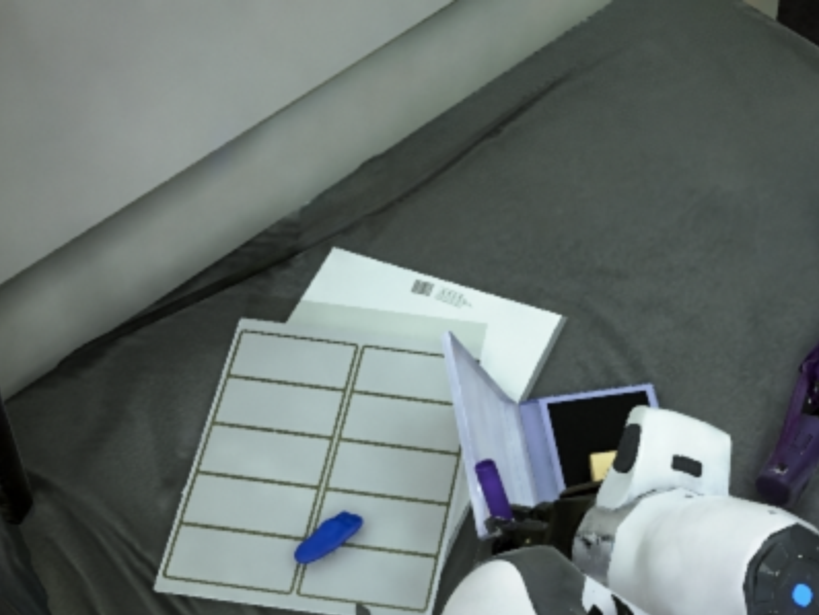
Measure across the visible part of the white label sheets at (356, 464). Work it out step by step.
True span ≈ 21.7 cm
Edge pixels: (203, 433), (458, 485)
Apparent span = √((458 - 203)² + (485 - 433)²) = 260 px
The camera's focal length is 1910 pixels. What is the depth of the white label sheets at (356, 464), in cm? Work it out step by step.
Depth = focal length · true span / apparent span = 1910 · 21.7 / 260 = 159.4 cm
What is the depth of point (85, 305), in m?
1.60
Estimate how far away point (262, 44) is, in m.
1.58
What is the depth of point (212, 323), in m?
1.66
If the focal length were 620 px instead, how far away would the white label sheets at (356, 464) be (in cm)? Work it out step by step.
Depth = focal length · true span / apparent span = 620 · 21.7 / 260 = 51.7 cm
